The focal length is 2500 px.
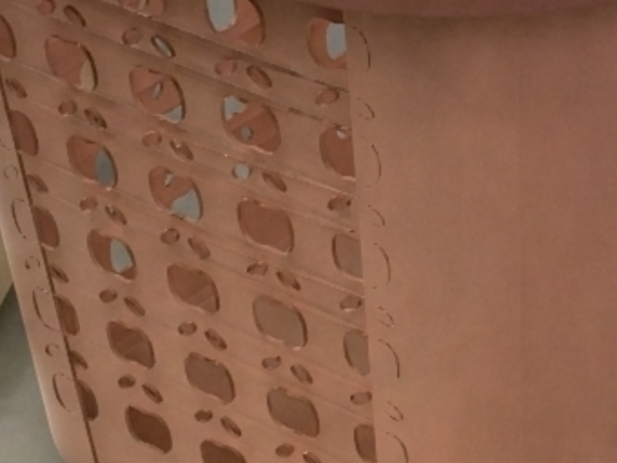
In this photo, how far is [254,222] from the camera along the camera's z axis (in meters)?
0.65

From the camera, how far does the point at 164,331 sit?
52.4 centimetres

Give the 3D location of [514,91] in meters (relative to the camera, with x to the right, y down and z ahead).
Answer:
(0.036, -0.024, 0.438)

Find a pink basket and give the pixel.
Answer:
(385, 349)

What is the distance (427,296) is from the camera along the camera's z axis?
46.6 centimetres

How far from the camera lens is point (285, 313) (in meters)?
0.64

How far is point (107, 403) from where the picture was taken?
0.55m

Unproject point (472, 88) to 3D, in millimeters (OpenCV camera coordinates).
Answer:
(29, -25, 437)

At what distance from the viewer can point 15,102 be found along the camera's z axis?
51.7 cm

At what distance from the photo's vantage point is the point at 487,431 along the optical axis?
482 mm

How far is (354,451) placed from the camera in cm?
50.2
